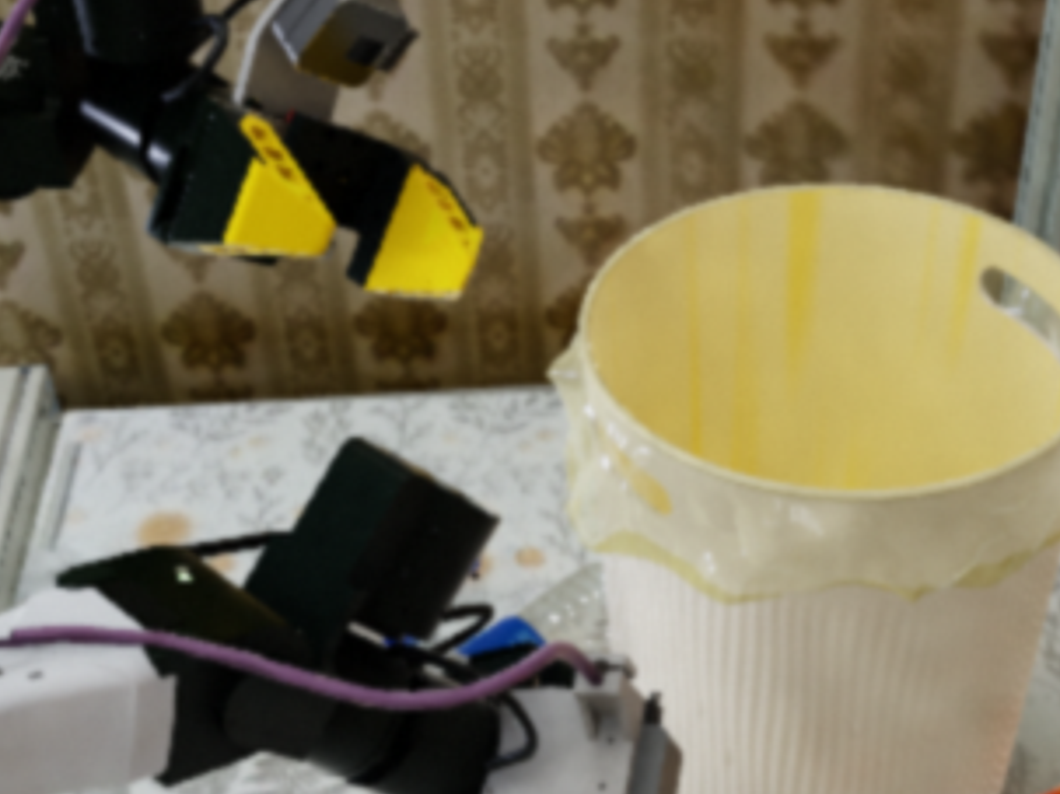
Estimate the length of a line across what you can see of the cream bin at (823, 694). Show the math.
Real span ≈ 24.6 cm
Edges: (567, 444), (1045, 615)
Apparent span = √((1045 - 567)² + (615 - 444)²) = 508 px
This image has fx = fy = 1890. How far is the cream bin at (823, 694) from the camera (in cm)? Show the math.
Distance = focal length × real span / apparent span = 1890 × 24.6 / 508 = 91.5 cm
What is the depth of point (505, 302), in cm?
139.8
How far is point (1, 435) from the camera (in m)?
1.355
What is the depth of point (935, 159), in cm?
133.4
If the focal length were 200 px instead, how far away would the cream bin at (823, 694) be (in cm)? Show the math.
Distance = focal length × real span / apparent span = 200 × 24.6 / 508 = 9.7 cm
